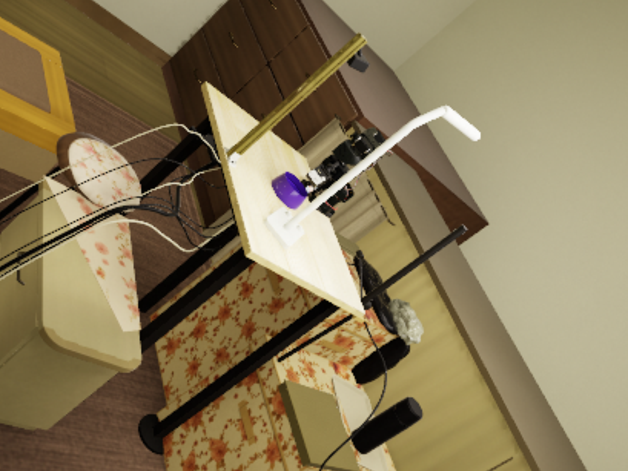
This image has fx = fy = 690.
**Question:** Find the difference in distance from the camera, the spot at column 324, row 28 versus the purple bowl near column 286, row 181. Give it in meters. Tell me briefly.
**Answer:** 1.44 m.

**Question:** Nearer to camera: the spot at column 364, row 82, or the spot at column 251, row 353? Tell me briefly.
**Answer:** The closer one is the spot at column 251, row 353.

**Question:** how far past the spot at column 303, row 358 is the spot at column 470, row 278, depth-wise
Give it in meters. Tell me briefly.
**Answer:** by 0.50 m

**Question:** Depth-wise, the spot at column 194, row 387 or the spot at column 353, row 65: which comes first? Tell me briefly.
**Answer:** The spot at column 353, row 65, it seems.

**Question:** Give me the direct distance from the purple bowl near column 286, row 181 to the spot at column 194, row 387. Give it in meters. Tell me briefly.
**Answer:** Around 0.66 m.

